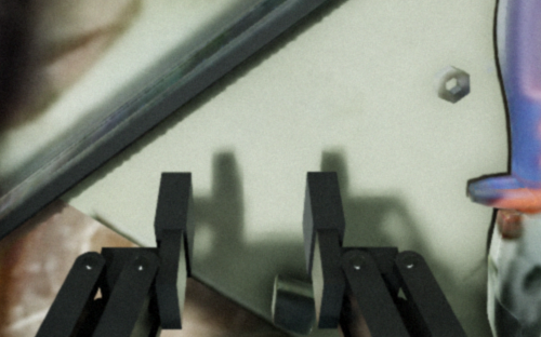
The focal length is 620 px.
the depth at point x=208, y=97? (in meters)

0.193 meters

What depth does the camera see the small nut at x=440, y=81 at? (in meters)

0.188 meters

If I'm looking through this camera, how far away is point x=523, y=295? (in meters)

0.207 meters

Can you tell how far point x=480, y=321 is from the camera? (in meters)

0.228 meters

